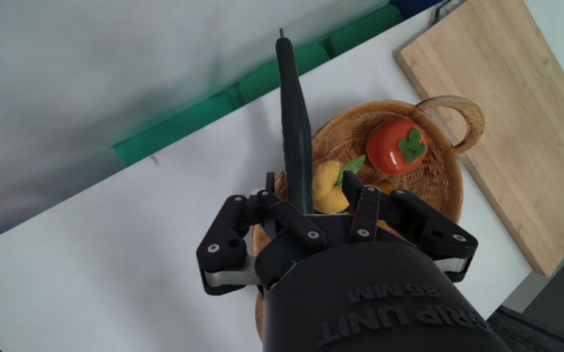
**Give the 3D distance separating the red orange persimmon at x=388, y=152 and the dark green cucumber at x=286, y=60. Use a full sentence.**
Going straight from the red orange persimmon at x=388, y=152 to the dark green cucumber at x=286, y=60 covers 19.9 cm.

**how far between point x=55, y=198 and point x=164, y=223
Use a full sentence.**
Measured in 3D, the distance from point x=55, y=198 to point x=164, y=223 is 57.1 cm.

**am i right that the dark green cucumber at x=286, y=60 is further from camera than the red orange persimmon at x=388, y=152**
Nope

**Find the distance between point x=278, y=125 and the camera. Use a full sentence.**
Point x=278, y=125 lies at roughly 36.7 cm from the camera.

**State how much farther from the camera point x=456, y=57 is than point x=408, y=213. Use a full sentence.**
How much farther point x=456, y=57 is than point x=408, y=213 from the camera: 27.9 cm.

